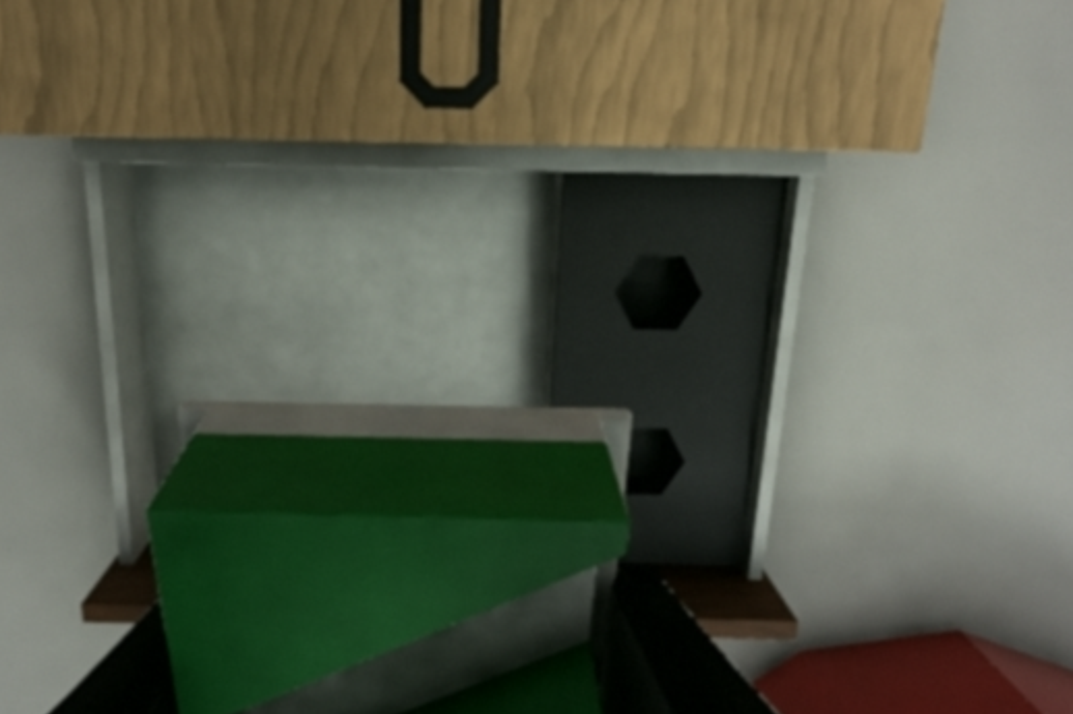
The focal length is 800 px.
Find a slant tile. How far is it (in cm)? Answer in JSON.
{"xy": [299, 611], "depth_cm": 8.0}
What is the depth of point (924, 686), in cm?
18.3
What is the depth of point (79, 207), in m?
0.178
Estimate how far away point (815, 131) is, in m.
0.124
